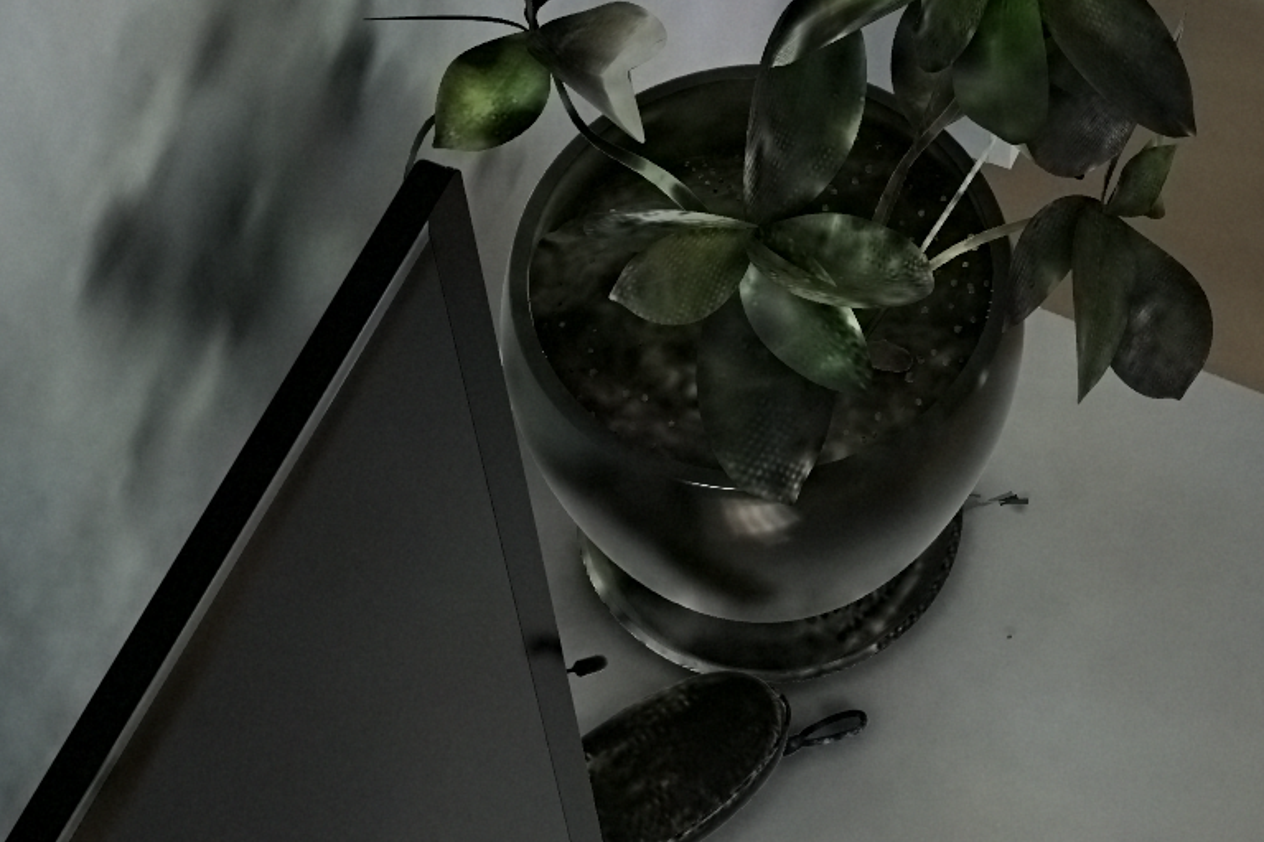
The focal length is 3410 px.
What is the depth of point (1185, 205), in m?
2.458
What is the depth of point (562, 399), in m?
1.454
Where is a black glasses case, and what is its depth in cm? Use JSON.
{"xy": [696, 767], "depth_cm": 157.4}
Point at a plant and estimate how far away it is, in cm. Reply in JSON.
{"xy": [711, 254], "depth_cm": 131.7}
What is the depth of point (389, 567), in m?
1.124
